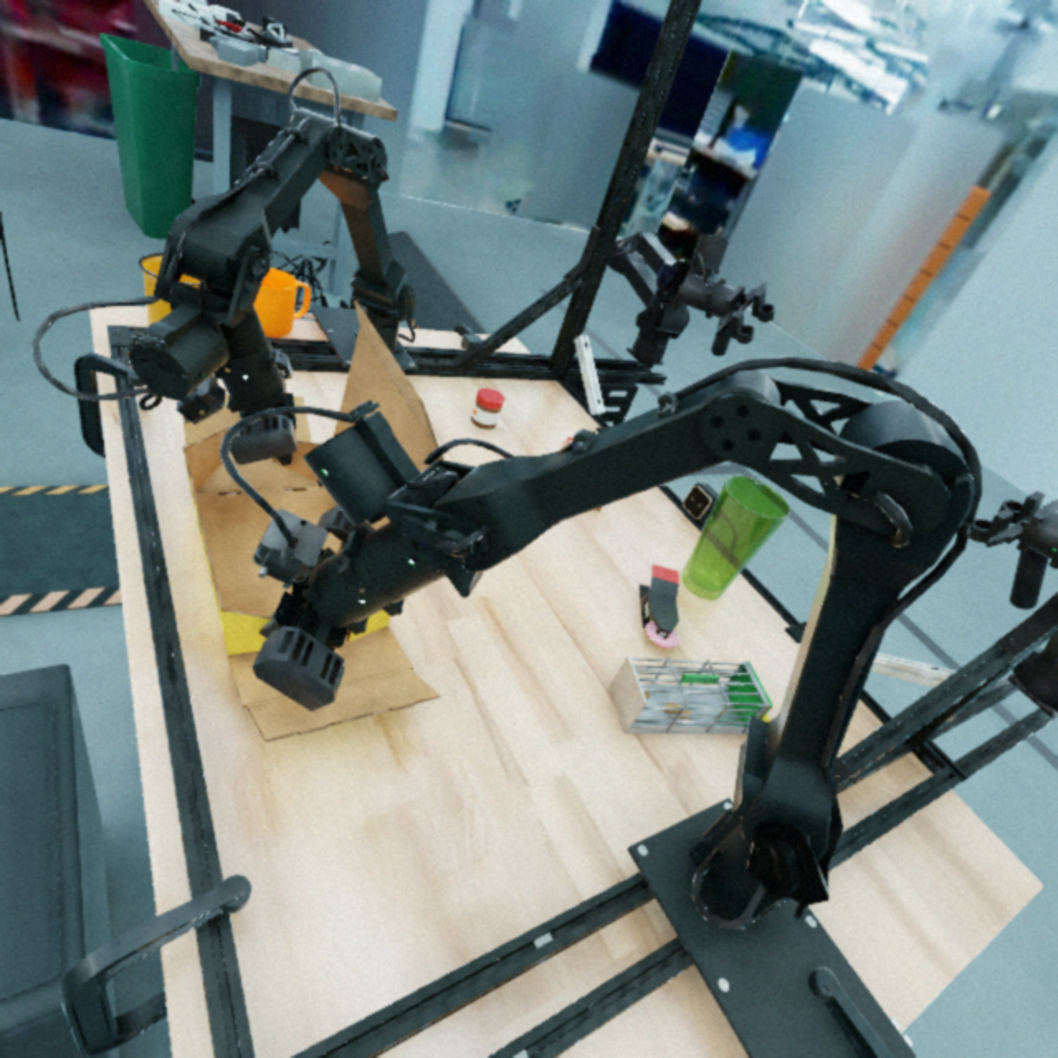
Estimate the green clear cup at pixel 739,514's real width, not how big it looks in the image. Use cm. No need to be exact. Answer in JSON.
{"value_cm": 8}
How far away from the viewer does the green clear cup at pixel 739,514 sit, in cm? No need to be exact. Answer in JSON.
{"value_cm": 78}
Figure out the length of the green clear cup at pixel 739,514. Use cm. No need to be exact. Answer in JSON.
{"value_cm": 17}
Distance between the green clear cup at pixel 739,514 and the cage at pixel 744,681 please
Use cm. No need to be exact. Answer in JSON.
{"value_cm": 20}
